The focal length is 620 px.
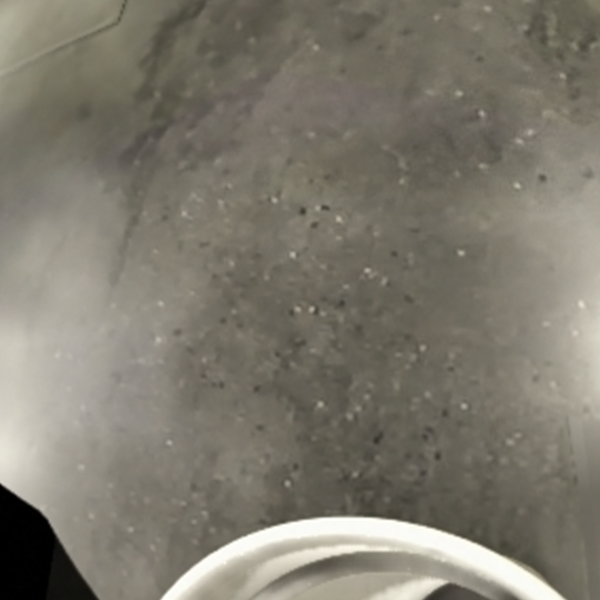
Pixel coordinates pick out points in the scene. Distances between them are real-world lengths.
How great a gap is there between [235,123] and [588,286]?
211mm

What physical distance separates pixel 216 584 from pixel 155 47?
38.5 cm

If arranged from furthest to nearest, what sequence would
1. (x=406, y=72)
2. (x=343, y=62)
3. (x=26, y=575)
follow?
(x=343, y=62), (x=406, y=72), (x=26, y=575)

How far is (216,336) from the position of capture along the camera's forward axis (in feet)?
0.96

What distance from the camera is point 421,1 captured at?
322 millimetres

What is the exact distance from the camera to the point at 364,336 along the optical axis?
0.26 metres

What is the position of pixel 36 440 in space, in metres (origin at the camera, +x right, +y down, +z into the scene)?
(-0.148, 0.078, 0.320)

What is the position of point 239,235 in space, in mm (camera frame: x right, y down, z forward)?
(-31, -32, 309)

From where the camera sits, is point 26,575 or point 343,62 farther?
point 343,62

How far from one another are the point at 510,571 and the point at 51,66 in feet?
1.62

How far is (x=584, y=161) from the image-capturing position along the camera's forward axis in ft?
0.82

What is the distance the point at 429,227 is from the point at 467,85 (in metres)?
0.08

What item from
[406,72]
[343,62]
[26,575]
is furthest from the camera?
[343,62]

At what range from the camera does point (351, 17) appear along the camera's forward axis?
1.106ft

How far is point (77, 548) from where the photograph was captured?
28.6cm

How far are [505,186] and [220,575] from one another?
0.709 ft

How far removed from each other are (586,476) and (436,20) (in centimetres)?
24.9

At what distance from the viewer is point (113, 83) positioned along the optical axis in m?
0.41

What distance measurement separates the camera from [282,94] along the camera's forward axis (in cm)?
33.4

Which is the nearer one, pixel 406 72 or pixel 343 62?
pixel 406 72

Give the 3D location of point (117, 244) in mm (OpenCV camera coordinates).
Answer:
(-105, -31, 344)

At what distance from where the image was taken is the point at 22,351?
34.7cm
